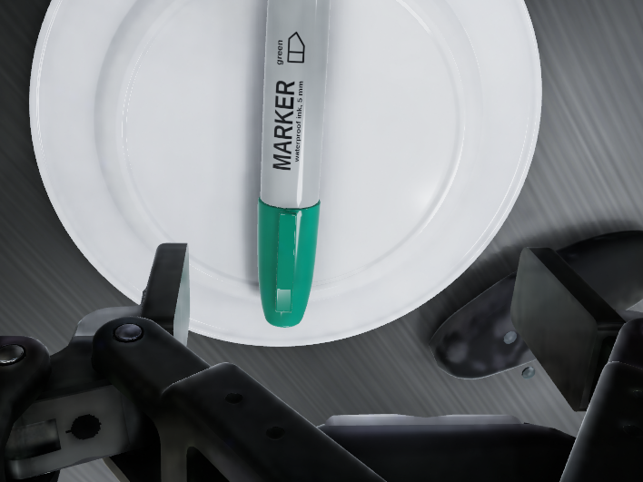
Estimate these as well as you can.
The depth of the spot at (345, 30) is 217 millimetres.
The range from the camera to the spot at (1, 33) is 215 millimetres.
The straight-line distance between the spot at (116, 49) and the spot at (17, 316) is 121 millimetres.
In this photo, of the spot at (47, 237) and the spot at (116, 49), the one closer to the camera is the spot at (116, 49).
The range from the camera to the spot at (17, 316) is 263 millimetres.
From where the picture was taken, the spot at (212, 118) is about 224 millimetres away.
The camera sees the spot at (494, 4) at a depth of 229 millimetres.
